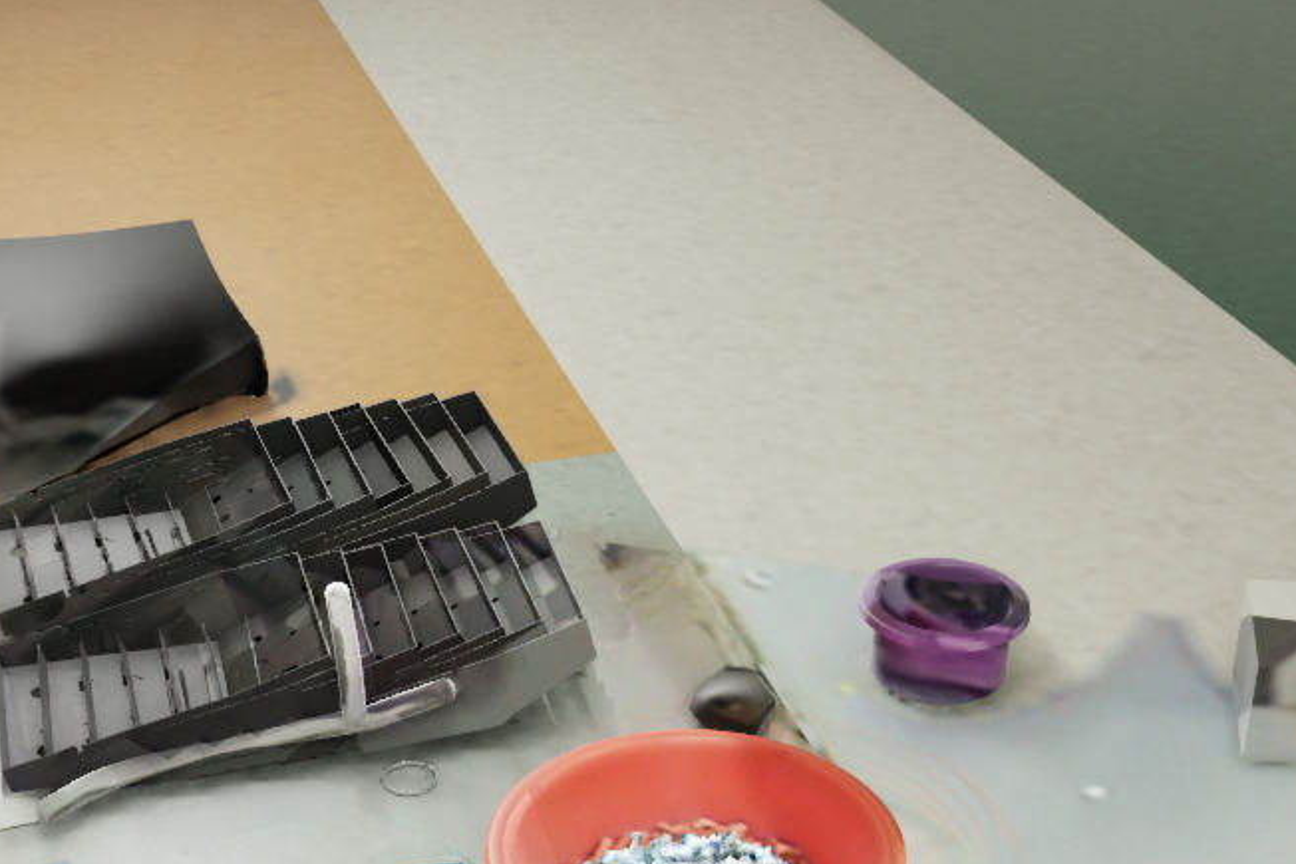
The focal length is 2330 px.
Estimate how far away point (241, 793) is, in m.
1.43
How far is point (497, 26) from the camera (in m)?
2.80
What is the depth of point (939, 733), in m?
1.49
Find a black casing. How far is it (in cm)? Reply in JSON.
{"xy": [450, 559], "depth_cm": 155.9}
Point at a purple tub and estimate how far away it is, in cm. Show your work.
Location: (951, 616)
Edges: (872, 632), (1021, 632)
Apparent size = 1021 - 872 = 149 px
True size ~ 9.7 cm
Depth = focal length * true size / apparent size = 2330 * 9.7 / 149 = 151.7 cm
